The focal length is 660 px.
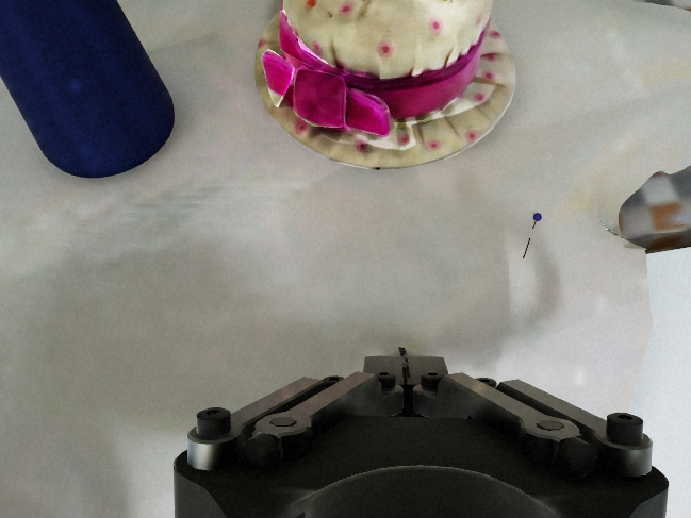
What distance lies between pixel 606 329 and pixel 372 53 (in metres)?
0.134

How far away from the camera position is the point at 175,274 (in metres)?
0.296

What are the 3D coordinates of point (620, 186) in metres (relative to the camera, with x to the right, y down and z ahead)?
(0.122, -0.032, 0.289)

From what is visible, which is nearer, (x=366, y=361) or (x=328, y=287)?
(x=366, y=361)

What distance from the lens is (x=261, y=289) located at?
289 mm

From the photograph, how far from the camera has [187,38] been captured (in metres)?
0.330

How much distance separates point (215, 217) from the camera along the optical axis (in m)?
0.293

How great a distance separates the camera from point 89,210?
0.282 meters

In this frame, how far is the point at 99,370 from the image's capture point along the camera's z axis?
275 millimetres

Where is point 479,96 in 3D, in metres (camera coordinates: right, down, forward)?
(0.061, -0.074, 0.298)

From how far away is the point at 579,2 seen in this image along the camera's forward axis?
0.342 m

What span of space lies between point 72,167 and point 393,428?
0.658ft

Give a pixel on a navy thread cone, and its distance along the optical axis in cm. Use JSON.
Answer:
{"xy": [72, 66], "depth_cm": 24.3}

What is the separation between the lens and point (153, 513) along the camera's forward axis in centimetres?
24.4

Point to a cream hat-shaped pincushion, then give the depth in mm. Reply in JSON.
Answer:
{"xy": [354, 72], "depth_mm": 264}

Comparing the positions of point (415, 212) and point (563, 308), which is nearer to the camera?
point (563, 308)

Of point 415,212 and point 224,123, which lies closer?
point 415,212

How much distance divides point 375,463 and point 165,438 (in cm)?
15.5

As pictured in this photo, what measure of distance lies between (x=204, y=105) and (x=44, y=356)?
12.9cm
